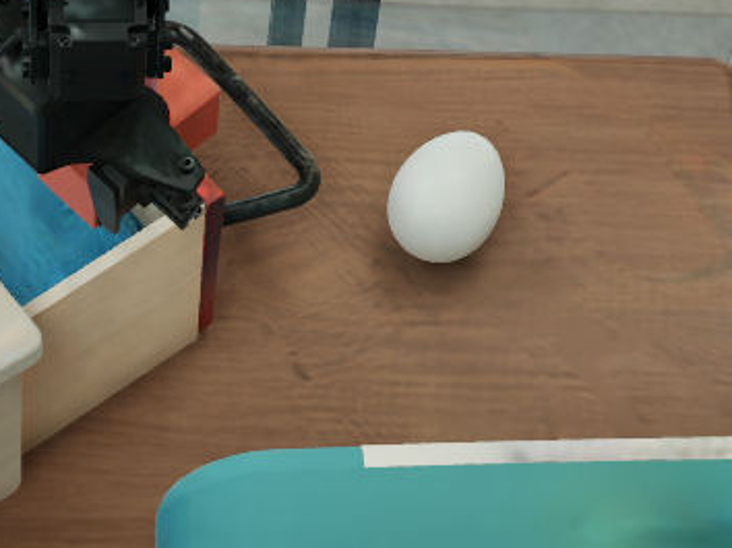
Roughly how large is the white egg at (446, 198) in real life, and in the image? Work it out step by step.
Actual size ≈ 5.3 cm
Edges: (401, 244), (495, 150)
Apparent size = √((495 − 401)² + (244 − 150)²) = 133 px
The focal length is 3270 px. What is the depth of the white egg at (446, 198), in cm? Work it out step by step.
Depth = focal length × actual size / apparent size = 3270 × 5.3 / 133 = 130.3 cm
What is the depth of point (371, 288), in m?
1.26
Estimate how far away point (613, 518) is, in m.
1.02
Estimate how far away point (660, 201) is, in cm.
128.7
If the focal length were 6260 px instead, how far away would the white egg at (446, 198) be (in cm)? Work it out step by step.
Depth = focal length × actual size / apparent size = 6260 × 5.3 / 133 = 249.5 cm
